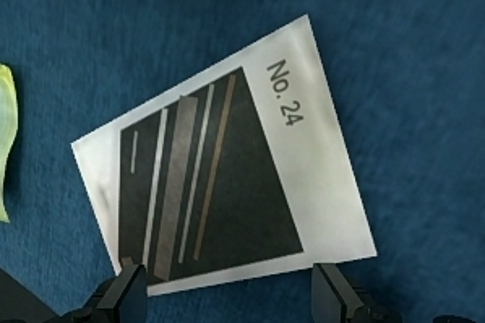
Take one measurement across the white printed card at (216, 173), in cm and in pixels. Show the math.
Physical size ≈ 9.1 cm
Opposite edges: (189, 78), (247, 279)
Apparent size = √((247 − 189)² + (279 − 78)²) = 209 px
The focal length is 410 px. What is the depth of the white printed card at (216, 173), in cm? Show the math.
Depth = focal length × physical size / apparent size = 410 × 9.1 / 209 = 17.9 cm
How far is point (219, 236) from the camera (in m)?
0.184
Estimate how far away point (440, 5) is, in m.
0.128
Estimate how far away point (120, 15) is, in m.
0.189
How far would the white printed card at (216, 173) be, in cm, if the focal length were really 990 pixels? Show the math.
Depth = focal length × physical size / apparent size = 990 × 9.1 / 209 = 43.1 cm
